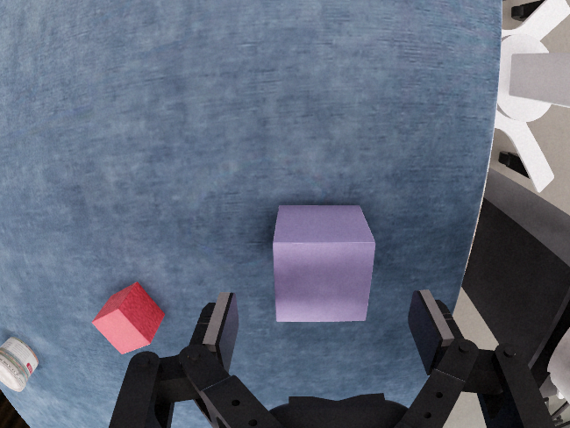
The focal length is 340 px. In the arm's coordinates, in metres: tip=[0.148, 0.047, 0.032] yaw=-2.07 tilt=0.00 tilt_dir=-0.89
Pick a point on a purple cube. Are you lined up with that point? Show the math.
Purple cube: at (307, 246)
Where the gripper would land: (323, 289)
Offset right in the picture ≈ -0.009 m
Offset up in the picture ≈ 0.026 m
Picture right, in the arm's axes = (cos(yaw), sin(yaw)) = (cos(-2.07), sin(-2.07)) = (-0.479, -0.878)
Picture up, in the arm's axes = (-sin(yaw), cos(yaw)) = (0.878, -0.479)
Move = offset right · picture right + offset up · picture up = -0.009 · (-0.479, -0.878) + 0.026 · (0.878, -0.479) = (0.027, -0.005) m
Goal = tip + move = (0.148, 0.047) + (0.027, -0.005) = (0.175, 0.042) m
Distance to move = √(0.027² + (-0.005)²) = 0.027 m
Lined up (within 0.02 m)? 0.027 ≥ 0.02, so no
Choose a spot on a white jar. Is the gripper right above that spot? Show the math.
White jar: at (27, 356)
Where the gripper would land: (323, 289)
Offset right in the picture ≈ -0.319 m
Offset up in the picture ≈ -0.149 m
Picture right, in the arm's axes = (cos(yaw), sin(yaw)) = (cos(-2.07), sin(-2.07)) = (-0.479, -0.878)
Picture up, in the arm's axes = (-sin(yaw), cos(yaw)) = (0.878, -0.479)
Move = offset right · picture right + offset up · picture up = -0.319 · (-0.479, -0.878) + (-0.149) · (0.878, -0.479) = (0.022, 0.351) m
Goal = tip + move = (0.148, 0.047) + (0.022, 0.351) = (0.170, 0.398) m
Distance to move = √(0.022² + 0.351²) = 0.352 m
Lined up (within 0.02 m)? 0.352 ≥ 0.02, so no
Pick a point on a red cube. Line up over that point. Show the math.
Red cube: at (122, 326)
Where the gripper would land: (323, 289)
Offset right in the picture ≈ -0.137 m
Offset up in the picture ≈ -0.050 m
Picture right, in the arm's axes = (cos(yaw), sin(yaw)) = (cos(-2.07), sin(-2.07)) = (-0.479, -0.878)
Picture up, in the arm's axes = (-sin(yaw), cos(yaw)) = (0.878, -0.479)
Move = offset right · picture right + offset up · picture up = -0.137 · (-0.479, -0.878) + (-0.050) · (0.878, -0.479) = (0.022, 0.144) m
Goal = tip + move = (0.148, 0.047) + (0.022, 0.144) = (0.170, 0.191) m
Distance to move = √(0.022² + 0.144²) = 0.146 m
Lined up to begin with (within 0.02 m)? 0.146 ≥ 0.02, so no
